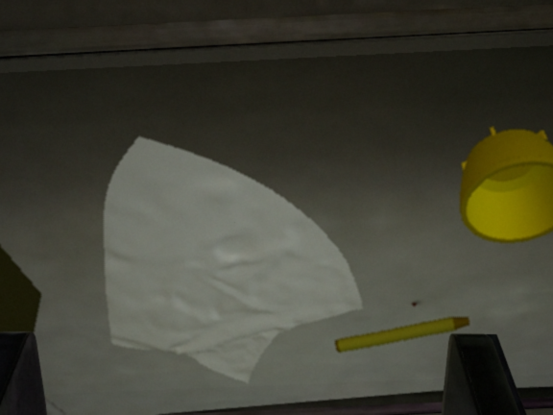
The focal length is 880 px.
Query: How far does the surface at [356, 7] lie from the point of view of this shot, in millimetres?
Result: The range from the camera to the surface at [356, 7] is 398 millimetres.
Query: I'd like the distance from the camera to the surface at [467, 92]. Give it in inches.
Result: In this image, the depth of the surface at [467, 92] is roughly 14.5 inches.
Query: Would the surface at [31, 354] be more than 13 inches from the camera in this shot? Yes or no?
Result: no
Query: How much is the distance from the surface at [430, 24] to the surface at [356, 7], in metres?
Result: From the surface at [430, 24] to the surface at [356, 7] it is 0.034 metres.
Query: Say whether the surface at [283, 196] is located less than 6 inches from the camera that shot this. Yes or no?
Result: no
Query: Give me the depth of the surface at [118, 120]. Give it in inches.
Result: In this image, the depth of the surface at [118, 120] is roughly 14.3 inches.
